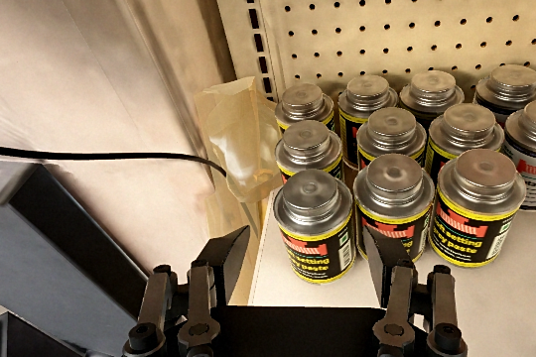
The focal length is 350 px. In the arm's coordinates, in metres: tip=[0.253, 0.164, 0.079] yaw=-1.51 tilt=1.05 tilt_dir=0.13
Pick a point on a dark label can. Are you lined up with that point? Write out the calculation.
Dark label can: pixel (469, 218)
Going straight down, the gripper lands at: (328, 324)
Offset right in the picture ≈ 0.118 m
Offset up in the picture ≈ 0.049 m
Picture right, in the arm's axes = (cos(yaw), sin(yaw)) = (cos(-1.51), sin(-1.51)) = (0.061, -0.998)
Picture up, in the arm's axes = (-sin(yaw), cos(yaw)) = (0.998, 0.061)
Move = offset right × picture right + offset up × picture up = 0.118 × (0.061, -0.998) + 0.049 × (0.998, 0.061) = (0.056, -0.115) m
New position = tip + move = (0.253, 0.164) + (0.056, -0.115) = (0.309, 0.049) m
Length of the move = √(0.056² + (-0.115)²) = 0.128 m
Lined up (within 0.02 m)? 0.128 ≥ 0.02, so no
